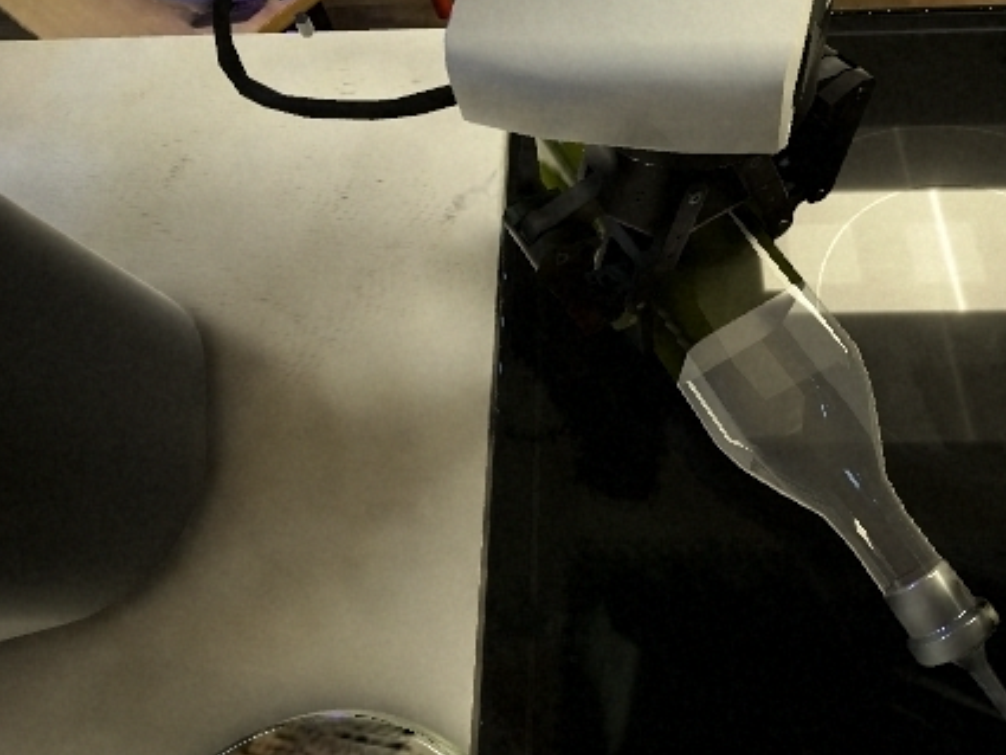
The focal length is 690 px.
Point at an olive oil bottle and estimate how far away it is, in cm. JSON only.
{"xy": [822, 424], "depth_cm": 24.9}
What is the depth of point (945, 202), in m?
0.36
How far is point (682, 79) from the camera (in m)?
0.11
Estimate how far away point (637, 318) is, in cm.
28.5
